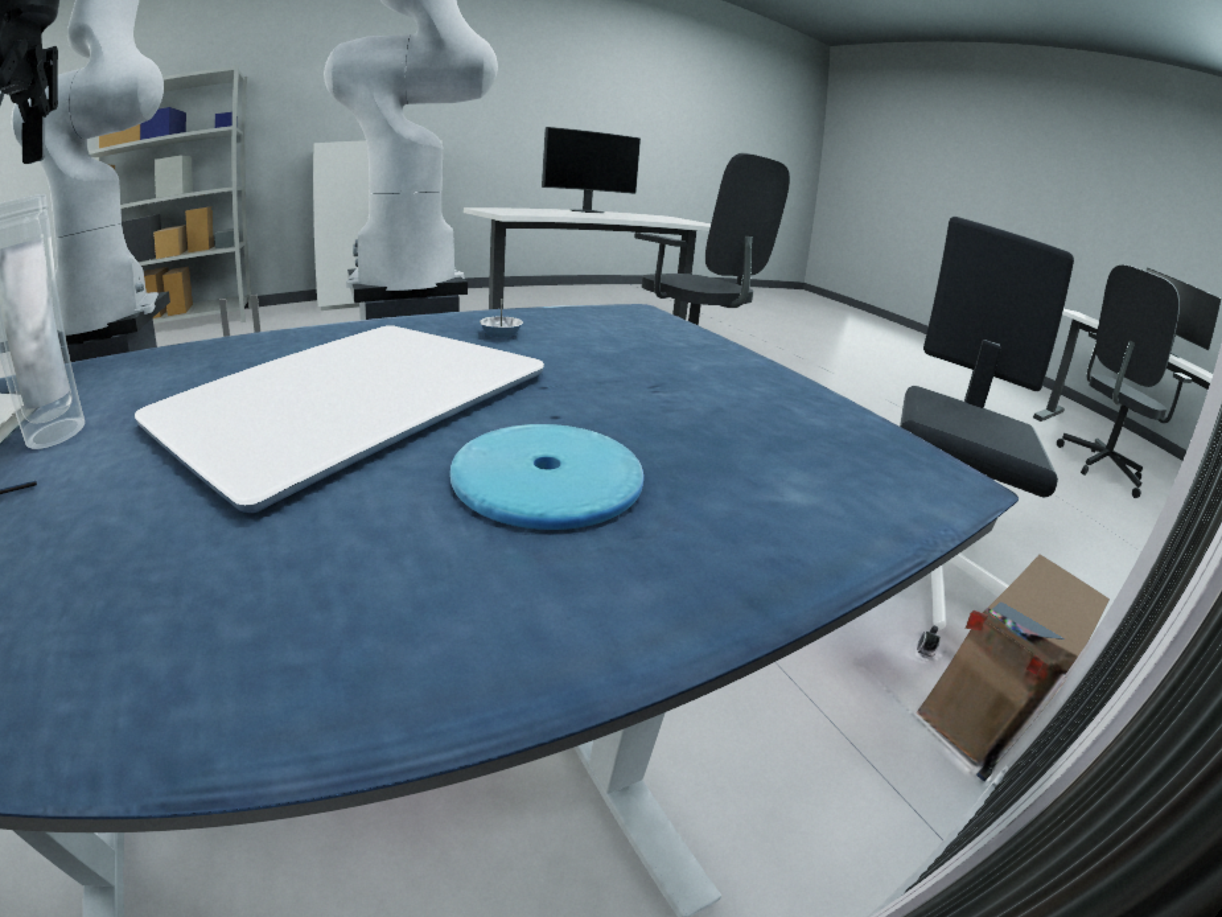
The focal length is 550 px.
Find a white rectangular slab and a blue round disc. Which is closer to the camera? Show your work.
White rectangular slab: at (295, 420), depth ≈ 34.1 cm
Blue round disc: at (552, 497), depth ≈ 29.2 cm
Comparison: 29.2 < 34.1
Closer: blue round disc
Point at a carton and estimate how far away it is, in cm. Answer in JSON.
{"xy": [1025, 666], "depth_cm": 70.3}
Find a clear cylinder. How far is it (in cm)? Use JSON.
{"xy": [37, 356], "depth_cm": 27.6}
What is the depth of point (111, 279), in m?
0.568
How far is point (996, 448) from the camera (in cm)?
103.3
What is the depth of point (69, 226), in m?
0.494
